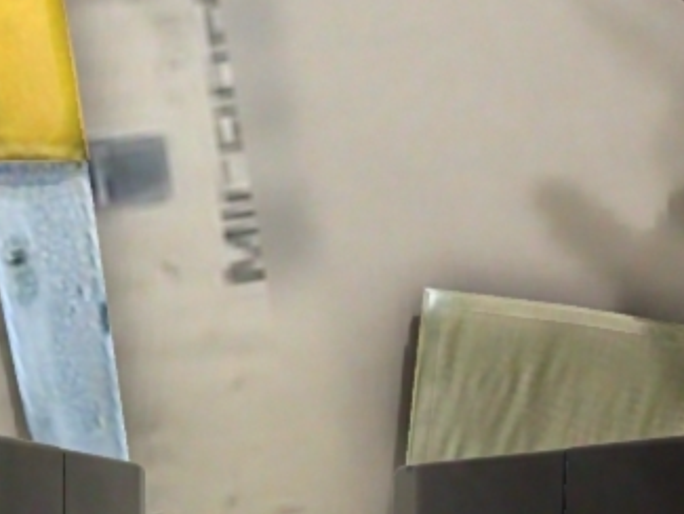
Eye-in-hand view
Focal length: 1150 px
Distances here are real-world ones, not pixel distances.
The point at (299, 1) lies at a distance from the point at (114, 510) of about 127 mm.
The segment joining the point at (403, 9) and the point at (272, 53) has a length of 26 mm.
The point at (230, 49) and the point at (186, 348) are 59 mm apart.
